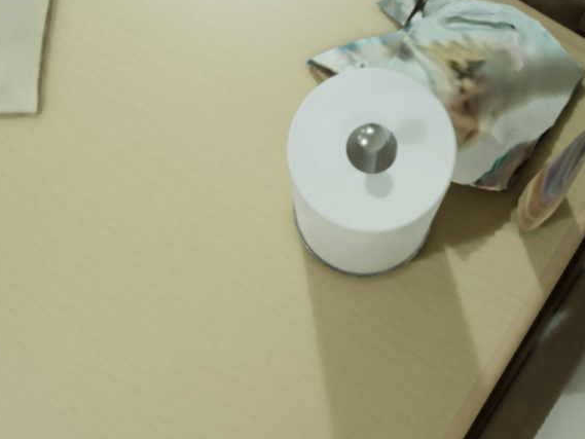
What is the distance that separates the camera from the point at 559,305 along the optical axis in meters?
1.948

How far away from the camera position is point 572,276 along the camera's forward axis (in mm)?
2010

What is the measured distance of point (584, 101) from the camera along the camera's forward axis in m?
1.321

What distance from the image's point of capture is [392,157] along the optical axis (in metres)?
1.094

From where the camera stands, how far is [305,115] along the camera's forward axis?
1.032 m

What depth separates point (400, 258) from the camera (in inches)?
48.92

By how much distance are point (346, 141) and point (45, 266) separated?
1.408ft

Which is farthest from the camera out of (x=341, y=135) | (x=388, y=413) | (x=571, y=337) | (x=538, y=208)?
(x=571, y=337)

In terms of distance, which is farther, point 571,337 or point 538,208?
point 571,337

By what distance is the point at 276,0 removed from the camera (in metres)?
1.351

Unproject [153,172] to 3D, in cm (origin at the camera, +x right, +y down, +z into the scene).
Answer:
(-14.6, -5.0, 132.5)

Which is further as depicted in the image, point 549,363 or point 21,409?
point 549,363

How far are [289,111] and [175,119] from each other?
0.121 m

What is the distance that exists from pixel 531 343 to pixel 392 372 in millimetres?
750

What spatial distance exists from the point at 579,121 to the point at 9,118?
0.604 m

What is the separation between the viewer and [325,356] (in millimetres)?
1287

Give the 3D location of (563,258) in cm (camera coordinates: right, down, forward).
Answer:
(28.1, 4.0, 129.6)
